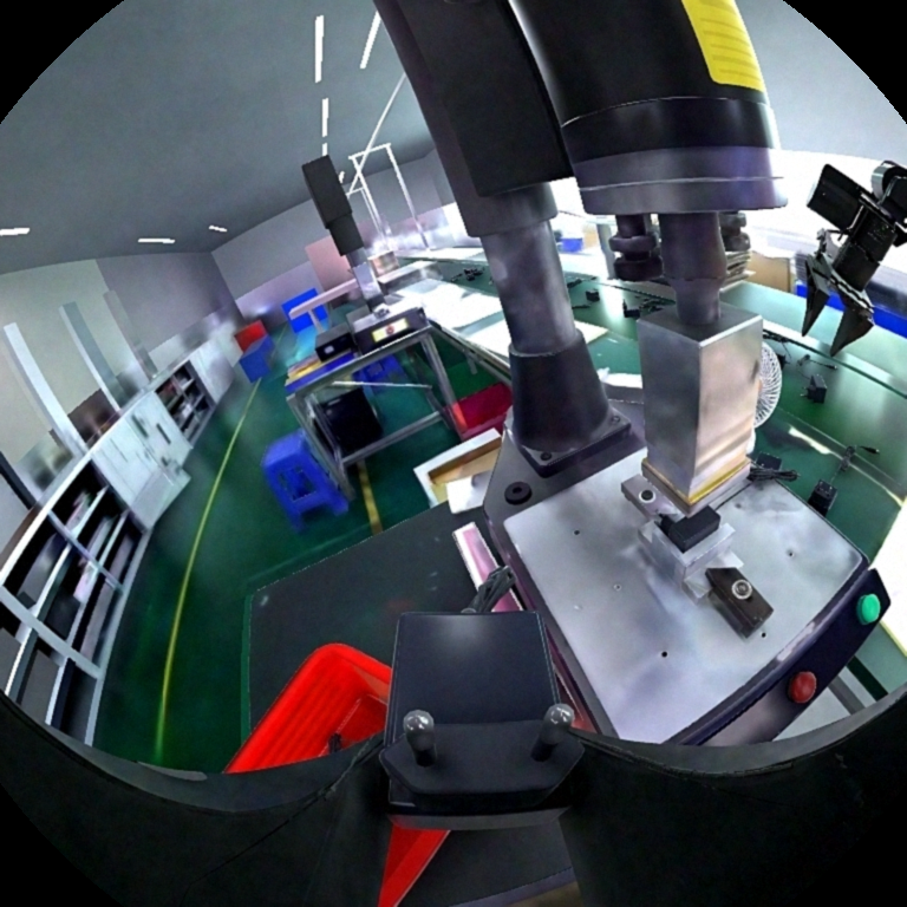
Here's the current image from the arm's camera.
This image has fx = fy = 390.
Guess how far the ultrasonic welder seen at 691,116 is from the lens.
10.2cm, roughly.
Give me the in-plane correction for aiming the gripper at the ultrasonic welder seen at 691,116.
Translate 10.2cm right and 21.5cm up.
Along the approach direction, how far must the gripper still advance to reach the black power adapter seen at 680,535?
24.0cm or so.
Say whether the arm needs to shift left or right to align with the black power adapter seen at 680,535.
Right!
